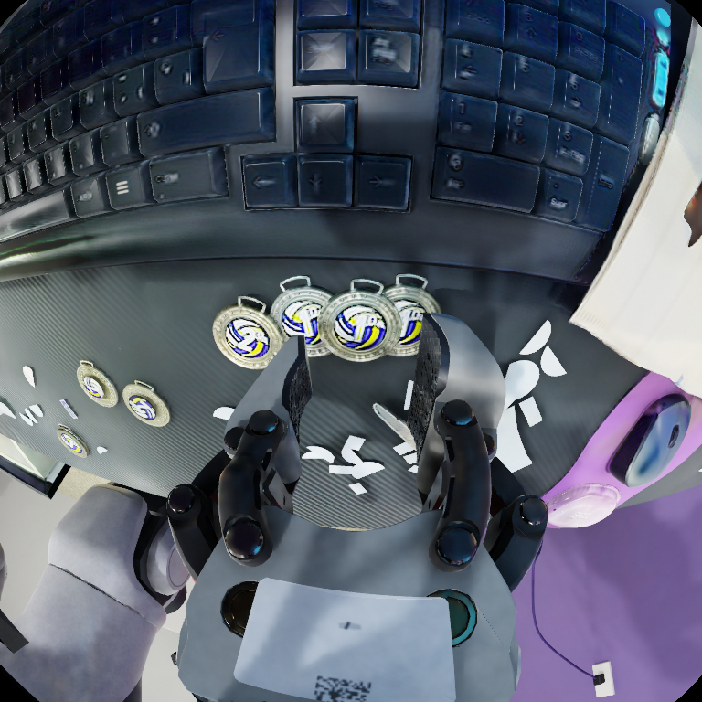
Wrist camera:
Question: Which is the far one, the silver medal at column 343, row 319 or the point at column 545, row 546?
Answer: the point at column 545, row 546

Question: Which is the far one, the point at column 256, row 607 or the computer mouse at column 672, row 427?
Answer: the computer mouse at column 672, row 427

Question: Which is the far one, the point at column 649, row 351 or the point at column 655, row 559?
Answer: the point at column 655, row 559

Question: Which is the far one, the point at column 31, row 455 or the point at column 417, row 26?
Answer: the point at column 31, row 455

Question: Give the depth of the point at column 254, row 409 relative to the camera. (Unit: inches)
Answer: 3.8 inches

